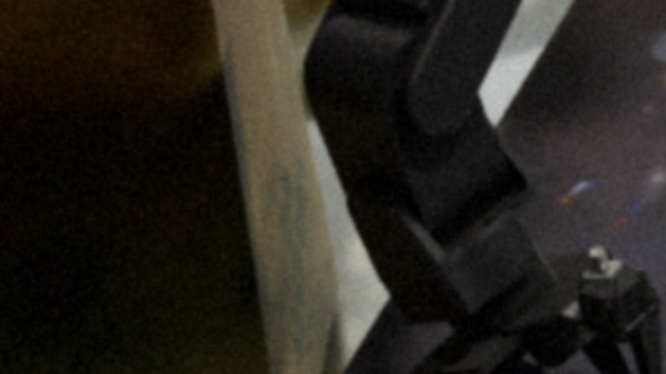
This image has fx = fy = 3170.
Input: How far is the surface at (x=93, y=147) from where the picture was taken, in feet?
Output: 7.7 feet.
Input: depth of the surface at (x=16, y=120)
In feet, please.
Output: The depth is 7.6 feet.
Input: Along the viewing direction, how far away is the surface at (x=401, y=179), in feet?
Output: It's about 4.9 feet away.
